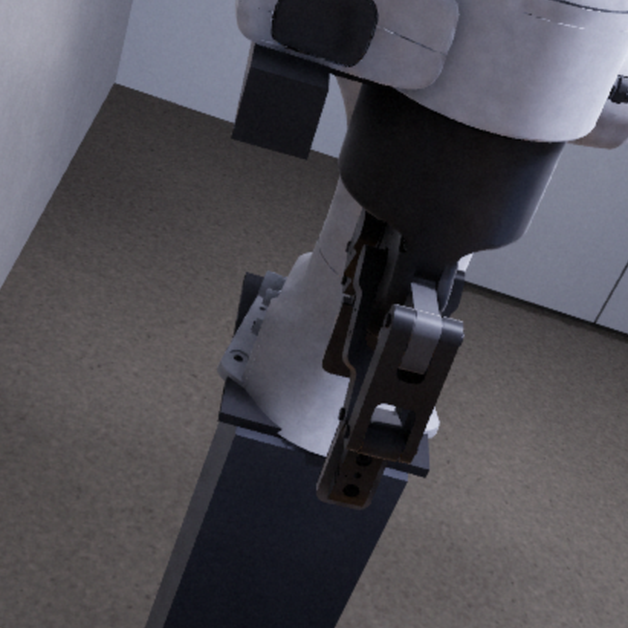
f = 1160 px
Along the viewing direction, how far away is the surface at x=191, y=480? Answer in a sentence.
I'd say 210.2 cm.
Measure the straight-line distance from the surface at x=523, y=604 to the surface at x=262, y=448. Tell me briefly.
About 135.8 cm.
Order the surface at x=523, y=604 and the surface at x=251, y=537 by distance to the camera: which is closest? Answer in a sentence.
The surface at x=251, y=537 is closest.
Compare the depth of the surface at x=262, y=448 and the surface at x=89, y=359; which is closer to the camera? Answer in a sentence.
The surface at x=262, y=448 is closest.
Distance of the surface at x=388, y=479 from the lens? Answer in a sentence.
It's 90.4 cm away.
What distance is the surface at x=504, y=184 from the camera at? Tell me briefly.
39.0 cm, roughly.
